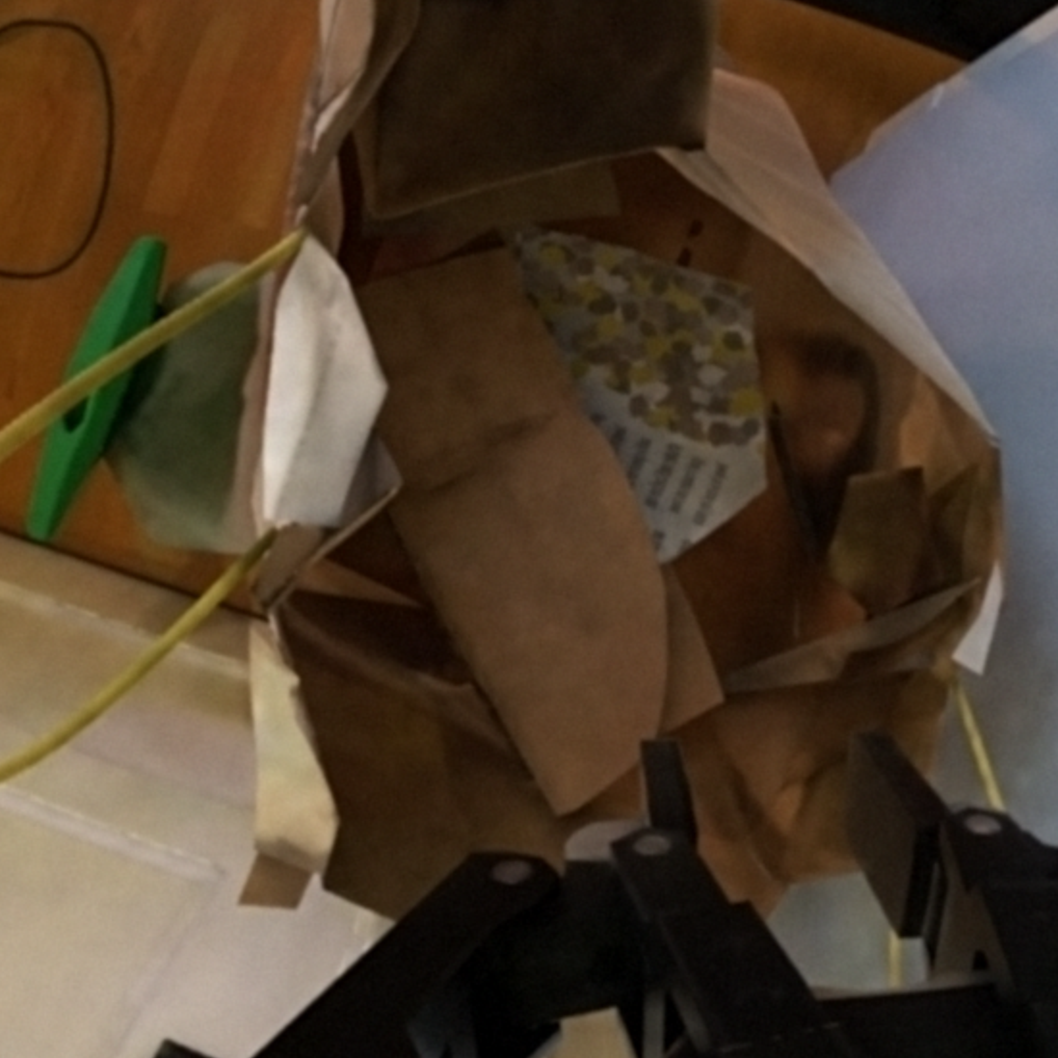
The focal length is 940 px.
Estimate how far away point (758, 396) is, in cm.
33.1
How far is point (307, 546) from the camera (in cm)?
17.7
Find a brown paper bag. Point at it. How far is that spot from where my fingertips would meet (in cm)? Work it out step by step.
Where the fingertips would meet: at (761, 783), depth ≈ 16.9 cm
Brown paper bag: at (503, 471), depth ≈ 31.4 cm
Forward = object depth - fingertip depth = 31.4 - 16.9 = 14.5 cm
Right of the fingertips ≈ -6.7 cm
Down from the fingertips ≈ -8.7 cm
Distance = √(forward² + right² + down²) = √(14.5² + (-6.7)² + (-8.7)²) = 18.2 cm
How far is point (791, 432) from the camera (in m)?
0.430
